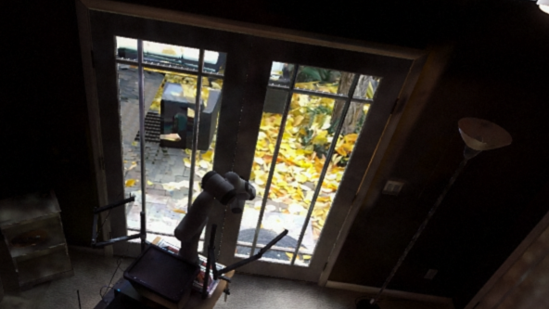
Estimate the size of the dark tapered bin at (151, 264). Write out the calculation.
Actual size ≈ 36.1 cm
Edges: (135, 258), (189, 286)
Size in the image = √((189 - 135)² + (286 - 258)²) = 61 px
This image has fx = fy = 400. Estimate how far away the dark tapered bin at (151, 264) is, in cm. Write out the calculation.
Distance from the camera = focal length · actual size / size in the image = 400 · 36.1 / 61 = 236.7 cm
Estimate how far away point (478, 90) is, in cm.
234.1
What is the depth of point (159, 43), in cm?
229.5
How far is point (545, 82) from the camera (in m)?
2.281
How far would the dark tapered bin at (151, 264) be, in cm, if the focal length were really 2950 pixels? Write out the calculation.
Distance from the camera = focal length · actual size / size in the image = 2950 · 36.1 / 61 = 1745.8 cm
